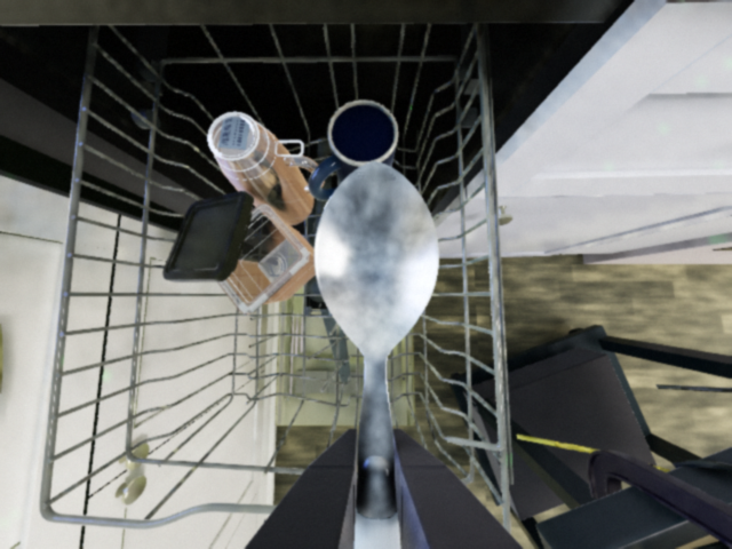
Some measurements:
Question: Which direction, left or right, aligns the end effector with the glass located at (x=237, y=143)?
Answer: left

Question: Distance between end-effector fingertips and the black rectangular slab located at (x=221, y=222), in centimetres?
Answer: 25.2 centimeters

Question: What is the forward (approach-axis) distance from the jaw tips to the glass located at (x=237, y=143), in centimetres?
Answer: 10.6 centimeters

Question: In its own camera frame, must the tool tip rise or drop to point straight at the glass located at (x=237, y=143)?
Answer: up

